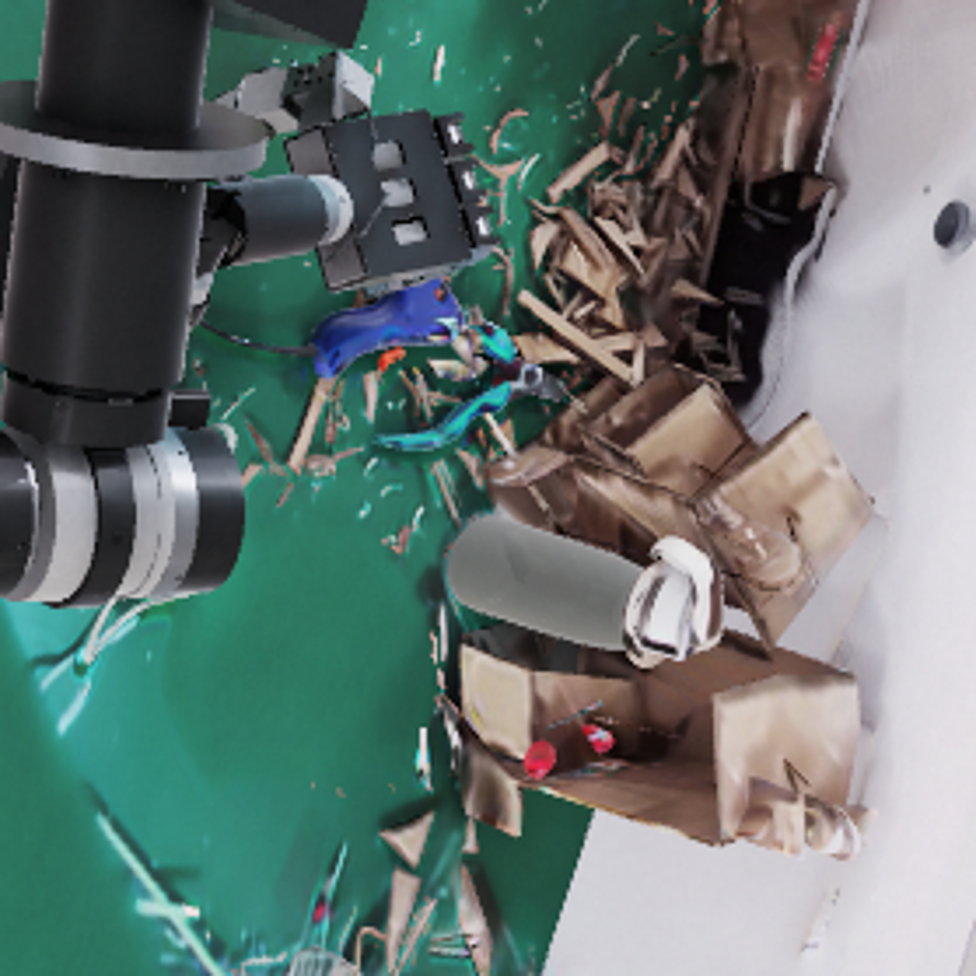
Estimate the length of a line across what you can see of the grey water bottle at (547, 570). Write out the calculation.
True span ≈ 6.6 cm
Opposite edges: (528, 629), (559, 535)
Apparent span = √((559 - 528)² + (629 - 535)²) = 99 px
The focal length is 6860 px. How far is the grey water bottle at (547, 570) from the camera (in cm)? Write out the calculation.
Distance from the camera = focal length × true span / apparent span = 6860 × 6.6 / 99 = 457.3 cm
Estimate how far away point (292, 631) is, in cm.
458.2
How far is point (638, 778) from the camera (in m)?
4.593
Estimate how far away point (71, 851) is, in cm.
449.7
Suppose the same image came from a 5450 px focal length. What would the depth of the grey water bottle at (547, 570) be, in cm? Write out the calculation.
Distance from the camera = focal length × true span / apparent span = 5450 × 6.6 / 99 = 363.3 cm
